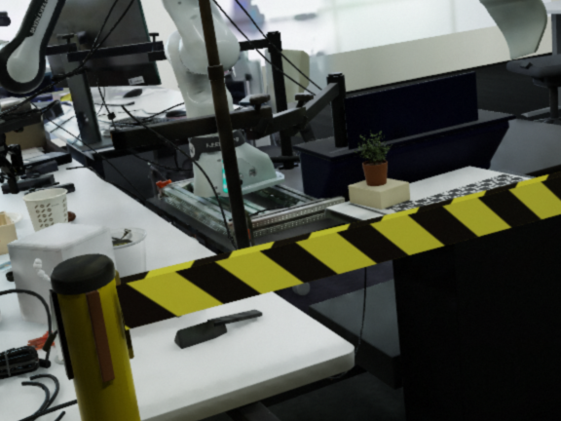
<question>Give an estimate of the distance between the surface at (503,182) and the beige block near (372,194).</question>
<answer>Approximately 0.31 metres.</answer>
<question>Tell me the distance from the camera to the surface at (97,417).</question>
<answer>The camera is 0.87 metres from the surface at (97,417).</answer>
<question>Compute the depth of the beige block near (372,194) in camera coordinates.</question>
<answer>Maybe 1.81 metres.</answer>
